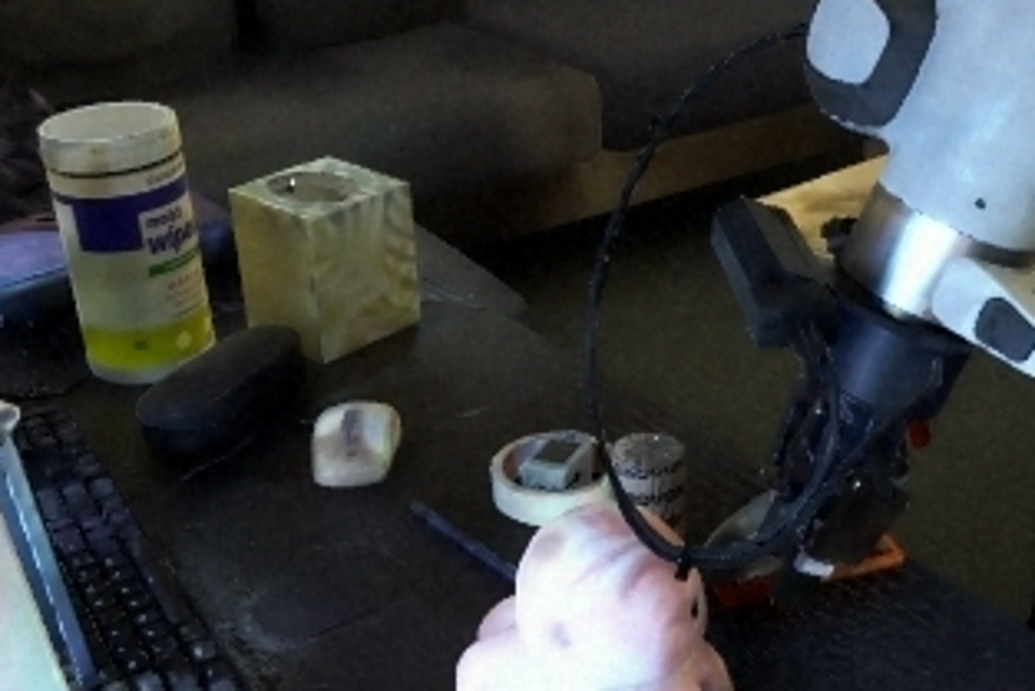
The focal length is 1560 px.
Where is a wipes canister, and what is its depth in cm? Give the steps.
Pixel: (133, 196)
Edge pixels: (66, 255), (194, 229)
Size in the image = sqrt((194 - 66)^2 + (255 - 229)^2) = 131 px
Actual size ≈ 10.4 cm
Depth = focal length * actual size / size in the image = 1560 * 10.4 / 131 = 123.8 cm
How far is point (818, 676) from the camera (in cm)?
92.3
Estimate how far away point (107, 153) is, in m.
1.211
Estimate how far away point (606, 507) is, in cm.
84.8
